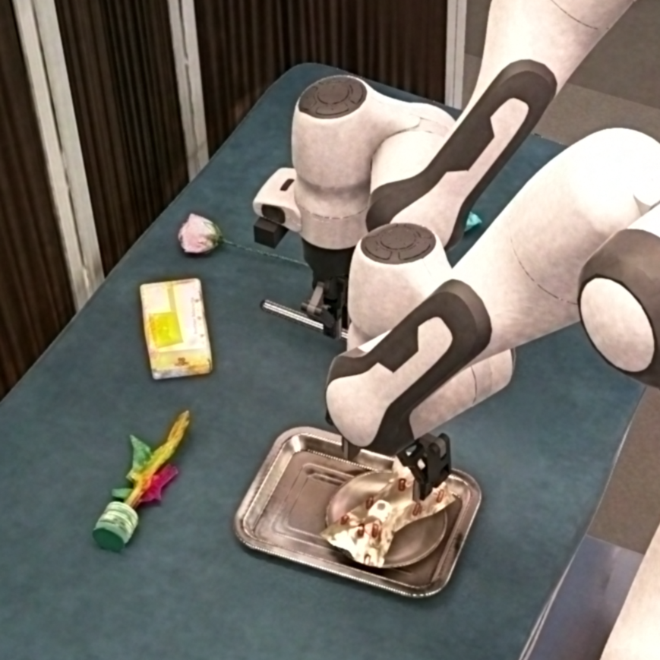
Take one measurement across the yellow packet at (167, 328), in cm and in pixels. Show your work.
Actual size ≈ 7.4 cm
Edge pixels: (145, 332), (206, 324)
Size in the image = √((206 - 145)² + (332 - 324)²) = 62 px
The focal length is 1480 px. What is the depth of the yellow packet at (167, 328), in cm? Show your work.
Depth = focal length × actual size / size in the image = 1480 × 7.4 / 62 = 176.6 cm
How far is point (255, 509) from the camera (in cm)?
164.4
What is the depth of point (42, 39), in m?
1.713
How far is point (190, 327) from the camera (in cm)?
179.9
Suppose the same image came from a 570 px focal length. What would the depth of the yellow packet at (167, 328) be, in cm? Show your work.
Depth = focal length × actual size / size in the image = 570 × 7.4 / 62 = 68.0 cm
